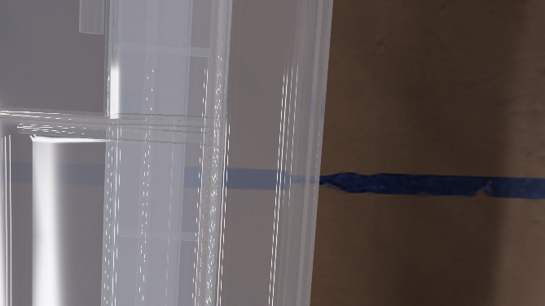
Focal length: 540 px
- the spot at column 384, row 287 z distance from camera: 27.1 cm
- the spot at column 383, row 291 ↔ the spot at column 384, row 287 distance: 0.2 cm
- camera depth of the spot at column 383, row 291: 27.2 cm
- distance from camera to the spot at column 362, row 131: 26.0 cm
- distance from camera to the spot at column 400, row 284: 27.1 cm
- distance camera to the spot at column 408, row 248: 26.9 cm
